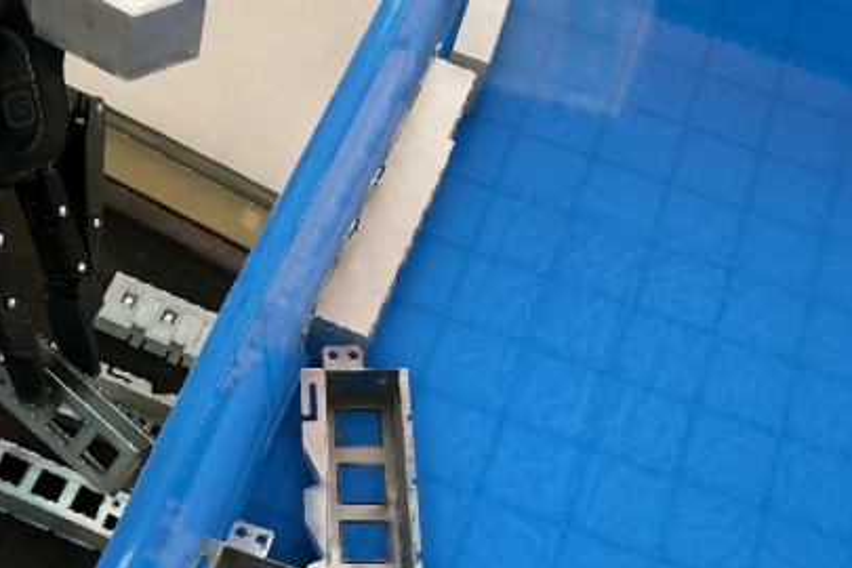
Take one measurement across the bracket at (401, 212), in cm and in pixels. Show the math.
Physical span ≈ 2.3 cm
Edge pixels: (364, 196), (422, 222)
Span in pixels = sqrt((422 - 364)^2 + (222 - 196)^2) = 64 px
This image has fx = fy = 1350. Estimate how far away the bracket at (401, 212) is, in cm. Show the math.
Depth = focal length * physical span / span in pixels = 1350 * 2.3 / 64 = 48.5 cm
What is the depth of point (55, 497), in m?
0.693
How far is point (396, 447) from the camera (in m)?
0.448
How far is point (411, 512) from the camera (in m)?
0.417
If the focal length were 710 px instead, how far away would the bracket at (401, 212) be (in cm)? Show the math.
Depth = focal length * physical span / span in pixels = 710 * 2.3 / 64 = 25.5 cm
